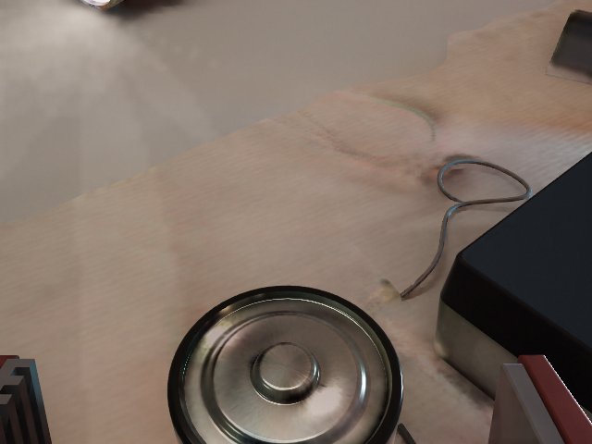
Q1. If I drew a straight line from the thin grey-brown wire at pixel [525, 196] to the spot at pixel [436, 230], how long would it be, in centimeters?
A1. 2.9

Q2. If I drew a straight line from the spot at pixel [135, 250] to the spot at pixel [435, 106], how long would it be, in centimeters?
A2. 12.0

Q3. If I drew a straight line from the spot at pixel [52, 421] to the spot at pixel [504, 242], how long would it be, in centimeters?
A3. 10.7

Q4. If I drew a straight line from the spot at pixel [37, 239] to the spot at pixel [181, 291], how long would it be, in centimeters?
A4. 4.8

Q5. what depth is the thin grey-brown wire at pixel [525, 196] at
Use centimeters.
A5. 18.9

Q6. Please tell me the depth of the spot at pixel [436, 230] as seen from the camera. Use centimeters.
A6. 18.6

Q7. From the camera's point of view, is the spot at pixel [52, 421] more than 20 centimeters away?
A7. No.

